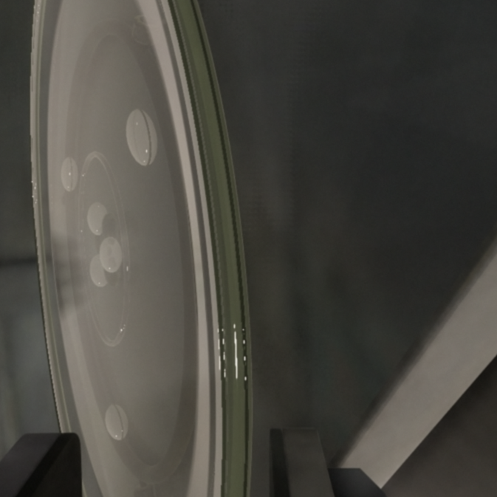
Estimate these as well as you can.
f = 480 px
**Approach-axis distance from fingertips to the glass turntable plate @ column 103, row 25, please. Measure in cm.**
Around 9.5 cm.

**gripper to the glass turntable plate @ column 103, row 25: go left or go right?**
Left.

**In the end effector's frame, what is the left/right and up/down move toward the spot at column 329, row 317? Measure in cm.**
Right 2.3 cm / up 1.9 cm.

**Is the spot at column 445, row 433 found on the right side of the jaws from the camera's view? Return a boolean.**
True

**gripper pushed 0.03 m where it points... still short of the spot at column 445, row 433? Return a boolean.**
True

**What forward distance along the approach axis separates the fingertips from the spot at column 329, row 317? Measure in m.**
Around 0.017 m.

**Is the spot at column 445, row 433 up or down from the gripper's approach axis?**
Down.

